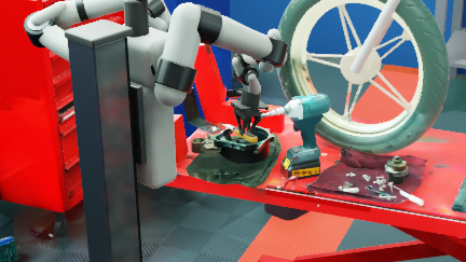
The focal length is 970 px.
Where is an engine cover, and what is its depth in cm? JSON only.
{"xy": [236, 147], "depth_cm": 295.8}
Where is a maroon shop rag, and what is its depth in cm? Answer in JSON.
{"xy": [417, 167], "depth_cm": 298.8}
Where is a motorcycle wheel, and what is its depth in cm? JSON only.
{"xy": [429, 41], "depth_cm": 282.5}
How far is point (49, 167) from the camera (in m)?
3.707
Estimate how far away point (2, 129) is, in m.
3.700
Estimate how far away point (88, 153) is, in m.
2.476
